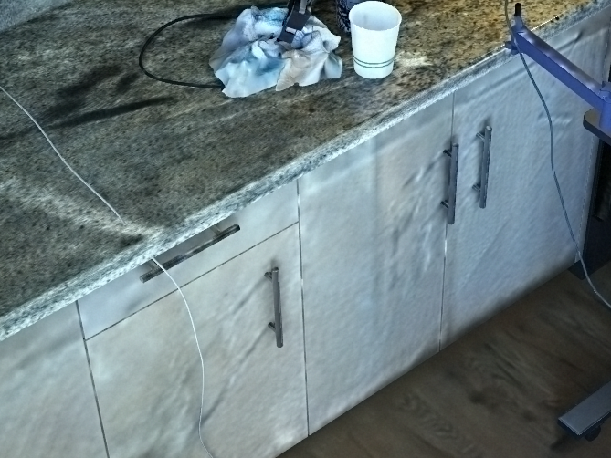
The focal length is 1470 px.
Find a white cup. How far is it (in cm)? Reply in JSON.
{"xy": [368, 57], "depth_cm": 248.8}
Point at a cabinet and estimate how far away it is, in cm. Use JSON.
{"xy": [383, 327], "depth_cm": 290.7}
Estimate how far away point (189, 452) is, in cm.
270.4
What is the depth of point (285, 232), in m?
2.52
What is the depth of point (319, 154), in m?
2.40
